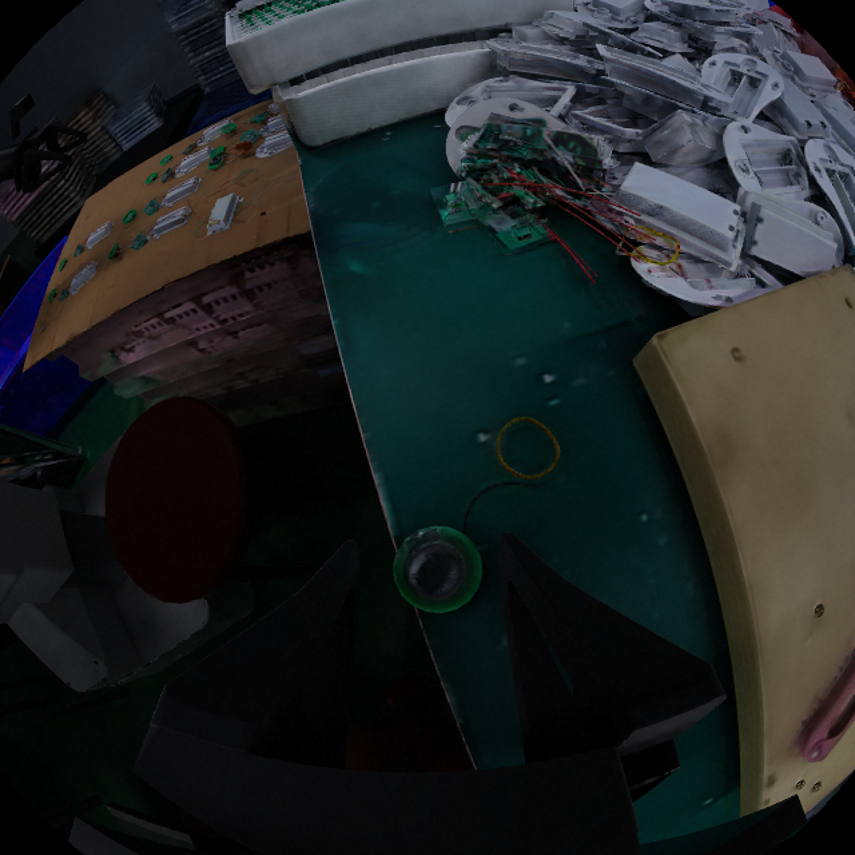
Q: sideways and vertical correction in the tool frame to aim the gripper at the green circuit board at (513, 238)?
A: right: 0.039 meters and up: 0.093 meters
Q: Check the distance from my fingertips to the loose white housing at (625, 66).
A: 0.244 meters
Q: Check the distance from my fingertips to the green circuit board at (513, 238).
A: 0.132 meters
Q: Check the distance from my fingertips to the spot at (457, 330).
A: 0.081 meters
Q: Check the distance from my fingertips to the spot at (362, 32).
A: 0.288 meters
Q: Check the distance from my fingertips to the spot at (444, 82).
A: 0.257 meters
